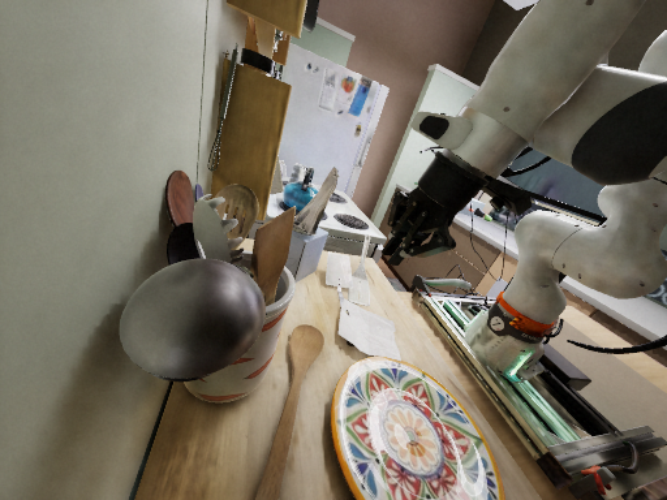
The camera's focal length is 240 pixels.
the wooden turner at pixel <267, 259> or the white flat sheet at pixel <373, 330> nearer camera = wooden turner
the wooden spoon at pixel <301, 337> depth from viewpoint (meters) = 0.478
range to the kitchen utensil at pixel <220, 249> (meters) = 0.204
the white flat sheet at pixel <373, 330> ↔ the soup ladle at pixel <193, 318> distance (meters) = 0.491
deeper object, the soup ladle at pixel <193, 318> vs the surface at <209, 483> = surface at <209, 483>
